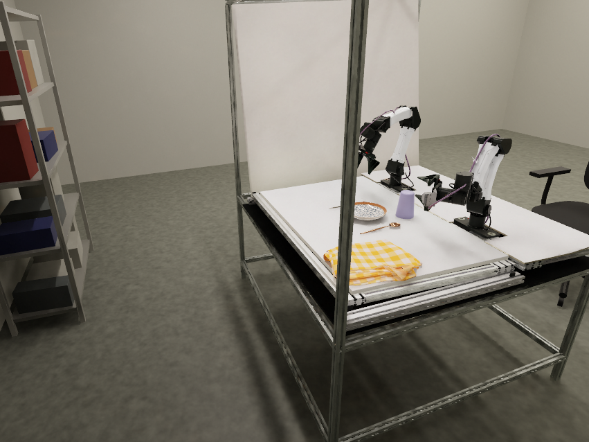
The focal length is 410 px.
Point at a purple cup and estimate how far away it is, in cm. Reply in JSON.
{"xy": [406, 196], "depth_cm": 192.1}
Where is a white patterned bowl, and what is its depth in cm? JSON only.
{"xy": [365, 208], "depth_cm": 206.8}
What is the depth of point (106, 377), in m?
2.144
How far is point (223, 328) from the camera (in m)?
2.456
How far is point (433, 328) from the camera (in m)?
2.367
